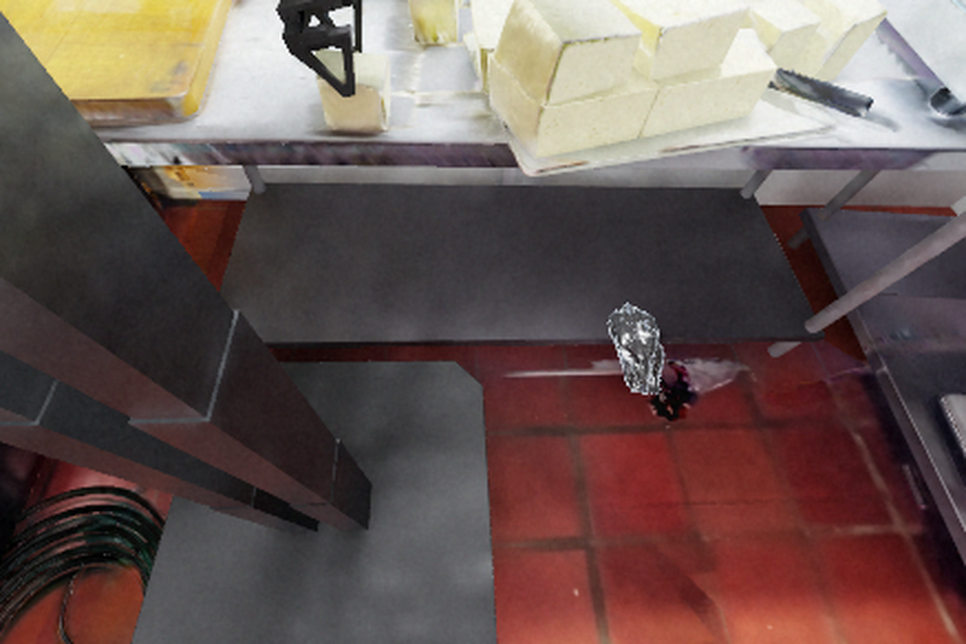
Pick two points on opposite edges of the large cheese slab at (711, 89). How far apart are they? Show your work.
Real size ≈ 18.4 cm
Endpoints: (639, 133), (769, 56)
Size in the image = √((769 − 639)² + (133 − 56)²) = 151 px
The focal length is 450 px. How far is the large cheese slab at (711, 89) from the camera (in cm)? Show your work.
Depth = focal length × real size / size in the image = 450 × 18.4 / 151 = 54.8 cm
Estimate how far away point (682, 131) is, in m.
0.578
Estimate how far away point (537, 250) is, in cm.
133.9
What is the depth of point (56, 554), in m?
0.981
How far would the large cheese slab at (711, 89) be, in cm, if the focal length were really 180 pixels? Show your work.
Depth = focal length × real size / size in the image = 180 × 18.4 / 151 = 21.9 cm
